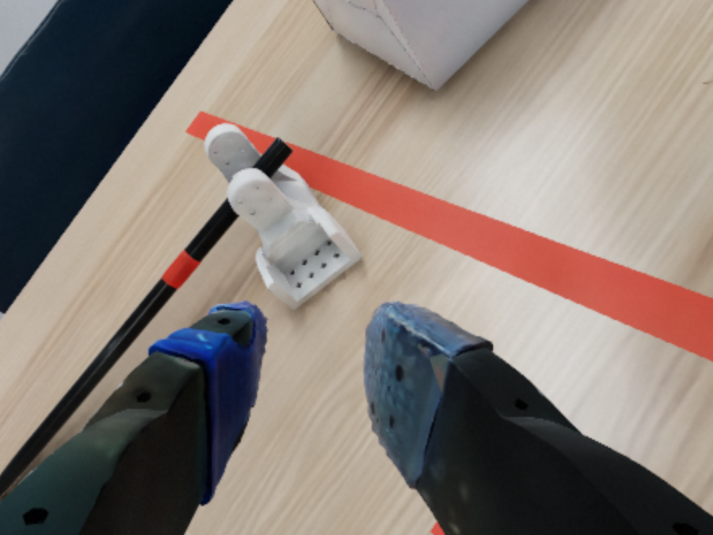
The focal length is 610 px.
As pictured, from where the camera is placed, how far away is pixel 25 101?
20.15 inches

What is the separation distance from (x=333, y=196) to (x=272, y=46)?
6.56 inches

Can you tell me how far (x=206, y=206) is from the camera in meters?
0.391

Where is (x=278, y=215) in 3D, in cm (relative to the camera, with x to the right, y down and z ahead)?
(-3.9, -2.5, 30.1)

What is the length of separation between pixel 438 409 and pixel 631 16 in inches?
10.41

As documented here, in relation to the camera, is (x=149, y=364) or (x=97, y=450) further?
(x=149, y=364)

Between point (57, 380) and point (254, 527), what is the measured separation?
202 mm

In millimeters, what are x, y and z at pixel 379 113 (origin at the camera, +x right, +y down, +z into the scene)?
(11, -85, 351)

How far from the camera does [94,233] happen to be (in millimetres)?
447

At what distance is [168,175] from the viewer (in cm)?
43.2

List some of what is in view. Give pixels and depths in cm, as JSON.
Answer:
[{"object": "black rod", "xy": [173, 283], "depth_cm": 32.6}, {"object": "white rod holder", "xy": [277, 212], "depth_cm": 29.9}]

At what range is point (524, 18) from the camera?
33.1 centimetres

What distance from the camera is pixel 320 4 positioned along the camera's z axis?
1.260ft

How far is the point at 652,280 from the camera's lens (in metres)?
0.235

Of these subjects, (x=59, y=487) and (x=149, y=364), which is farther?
(x=149, y=364)

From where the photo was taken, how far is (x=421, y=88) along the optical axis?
34.4 cm

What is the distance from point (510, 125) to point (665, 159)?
69 mm

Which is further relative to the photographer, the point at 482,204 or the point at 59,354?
the point at 59,354
